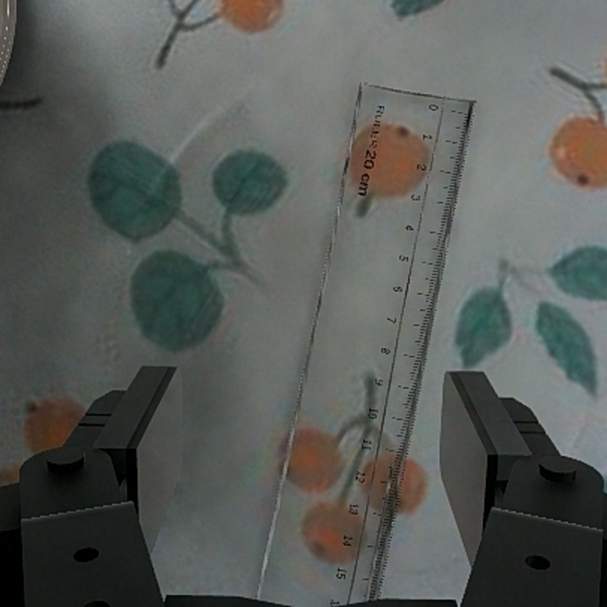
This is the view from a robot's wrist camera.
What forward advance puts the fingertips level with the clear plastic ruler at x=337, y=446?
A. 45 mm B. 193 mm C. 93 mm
C. 93 mm
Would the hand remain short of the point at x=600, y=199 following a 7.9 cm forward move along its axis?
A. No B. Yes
B. Yes
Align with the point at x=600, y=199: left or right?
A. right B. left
A. right
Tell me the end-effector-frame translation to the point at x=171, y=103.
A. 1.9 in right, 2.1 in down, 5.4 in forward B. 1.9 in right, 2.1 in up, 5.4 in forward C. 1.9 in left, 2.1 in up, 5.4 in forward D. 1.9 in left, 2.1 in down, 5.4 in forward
C. 1.9 in left, 2.1 in up, 5.4 in forward
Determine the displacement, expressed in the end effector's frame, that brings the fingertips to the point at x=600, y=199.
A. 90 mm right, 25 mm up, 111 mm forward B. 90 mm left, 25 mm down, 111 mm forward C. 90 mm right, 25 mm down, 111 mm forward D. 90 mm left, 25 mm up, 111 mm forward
A. 90 mm right, 25 mm up, 111 mm forward
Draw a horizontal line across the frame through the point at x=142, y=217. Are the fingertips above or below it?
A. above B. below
B. below
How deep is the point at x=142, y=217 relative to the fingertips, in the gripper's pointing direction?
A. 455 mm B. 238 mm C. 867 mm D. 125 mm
D. 125 mm
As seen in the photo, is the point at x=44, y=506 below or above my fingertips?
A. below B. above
A. below
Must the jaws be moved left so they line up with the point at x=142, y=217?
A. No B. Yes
B. Yes
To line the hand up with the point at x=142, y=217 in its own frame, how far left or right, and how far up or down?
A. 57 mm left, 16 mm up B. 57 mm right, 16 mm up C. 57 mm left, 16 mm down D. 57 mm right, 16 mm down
A. 57 mm left, 16 mm up
